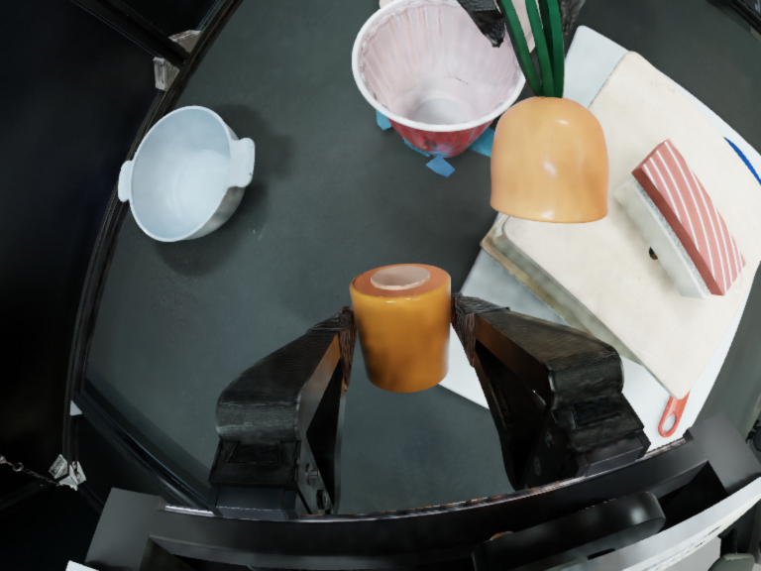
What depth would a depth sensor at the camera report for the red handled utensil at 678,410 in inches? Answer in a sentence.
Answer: It's roughly 9.5 inches from the lens.
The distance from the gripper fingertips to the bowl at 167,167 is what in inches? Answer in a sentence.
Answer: It measures 11.7 inches.
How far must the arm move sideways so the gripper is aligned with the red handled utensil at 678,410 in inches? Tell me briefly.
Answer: Looks like 10.4 inches right.
